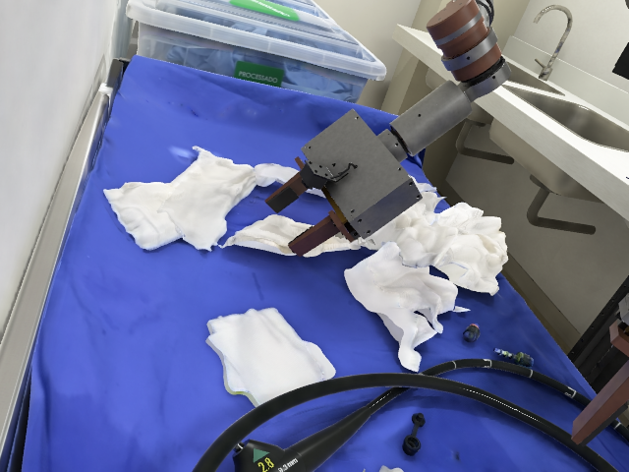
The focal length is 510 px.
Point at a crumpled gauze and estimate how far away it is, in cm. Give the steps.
Pixel: (396, 294)
Opposite edges: (375, 252), (435, 334)
Size in the image = √((435 − 375)² + (334 − 252)²) = 102 px
Physical size ≈ 12.5 cm
Distance = focal length × physical size / size in the image = 510 × 12.5 / 102 = 62.5 cm
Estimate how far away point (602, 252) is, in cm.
207.3
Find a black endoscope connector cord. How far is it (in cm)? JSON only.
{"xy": [256, 416], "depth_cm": 36.5}
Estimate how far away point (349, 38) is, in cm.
112.9
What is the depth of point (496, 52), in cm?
55.7
